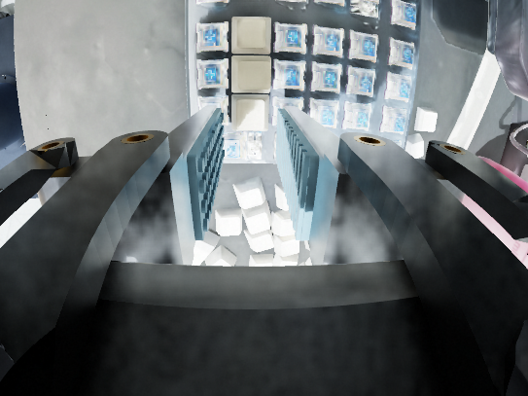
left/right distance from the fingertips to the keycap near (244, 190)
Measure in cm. Something like 0.3 centimeters to the left.
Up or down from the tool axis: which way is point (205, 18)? In the gripper's own frame, pointing straight at point (205, 18) requires the gripper to move up.
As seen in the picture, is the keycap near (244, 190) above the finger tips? No.
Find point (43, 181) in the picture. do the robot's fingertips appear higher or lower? In the picture, the robot's fingertips appear higher than point (43, 181).
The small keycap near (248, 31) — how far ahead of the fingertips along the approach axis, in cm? 1.7 centimeters ahead.
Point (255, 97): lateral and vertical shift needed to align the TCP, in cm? I'd say 0.2 centimeters to the right and 1.3 centimeters up.
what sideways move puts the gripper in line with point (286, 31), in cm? Close to 1.7 centimeters to the right.
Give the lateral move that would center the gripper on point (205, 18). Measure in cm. That's 2.2 centimeters to the left.
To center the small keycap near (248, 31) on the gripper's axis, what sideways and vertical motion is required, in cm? That's 0.1 centimeters to the left and 4.3 centimeters up.
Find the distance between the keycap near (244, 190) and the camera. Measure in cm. Approximately 17.5 centimeters.
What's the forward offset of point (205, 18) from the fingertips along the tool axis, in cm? I'd say 3.5 centimeters.
